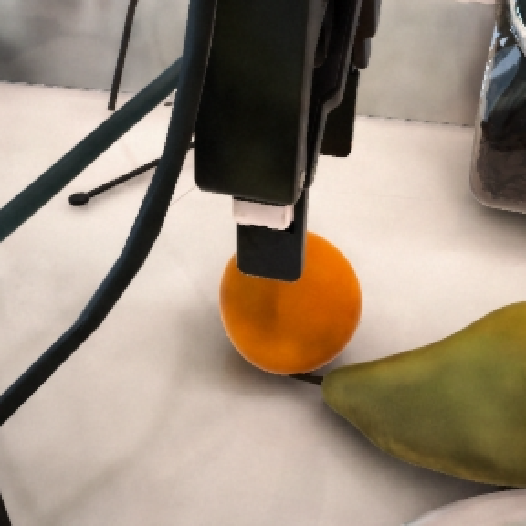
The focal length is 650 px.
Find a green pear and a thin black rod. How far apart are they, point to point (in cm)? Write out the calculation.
Green pear: at (473, 391), depth ≈ 22.8 cm
Thin black rod: at (94, 192), depth ≈ 44.1 cm
Gap in the image plane ≈ 20.8 cm
Depth gap = 44.1 − 22.8 = 21.3 cm
Distance = √(gap in the image plane² + depth gap²) = √(20.8² + 21.3²) = 29.8 cm
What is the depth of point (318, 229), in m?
0.41
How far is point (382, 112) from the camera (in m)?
0.59
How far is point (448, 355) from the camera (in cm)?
24.1
